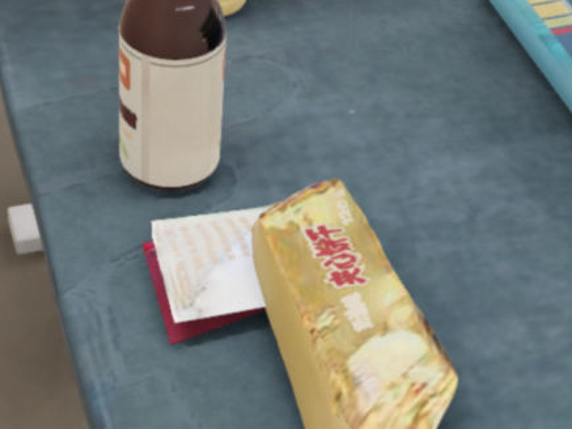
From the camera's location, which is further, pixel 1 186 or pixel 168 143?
pixel 1 186

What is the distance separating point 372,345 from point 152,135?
22.1 centimetres

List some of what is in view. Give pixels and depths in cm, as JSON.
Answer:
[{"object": "gold biscuit packet", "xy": [325, 266], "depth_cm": 87.4}, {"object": "dark brown bottle", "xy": [187, 152], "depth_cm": 96.3}, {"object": "white flat packet", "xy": [187, 289], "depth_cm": 89.3}]

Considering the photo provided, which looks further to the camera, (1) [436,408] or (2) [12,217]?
(2) [12,217]

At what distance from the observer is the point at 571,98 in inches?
41.82

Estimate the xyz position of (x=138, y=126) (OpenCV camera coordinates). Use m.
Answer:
(-0.098, -0.059, 0.952)

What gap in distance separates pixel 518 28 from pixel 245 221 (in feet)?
1.031

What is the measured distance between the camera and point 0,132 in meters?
2.160

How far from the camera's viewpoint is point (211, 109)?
3.121 ft

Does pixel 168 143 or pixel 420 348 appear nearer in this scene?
pixel 420 348

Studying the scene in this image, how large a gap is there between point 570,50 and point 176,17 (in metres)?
0.334

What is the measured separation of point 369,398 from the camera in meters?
0.814

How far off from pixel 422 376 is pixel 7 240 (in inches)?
49.52

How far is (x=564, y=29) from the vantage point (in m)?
1.088

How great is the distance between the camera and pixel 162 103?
0.931 meters

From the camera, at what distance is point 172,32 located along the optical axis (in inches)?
35.38

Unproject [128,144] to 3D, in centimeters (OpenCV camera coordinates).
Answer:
(-10.6, -4.7, 97.1)

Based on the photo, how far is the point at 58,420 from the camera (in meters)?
1.773
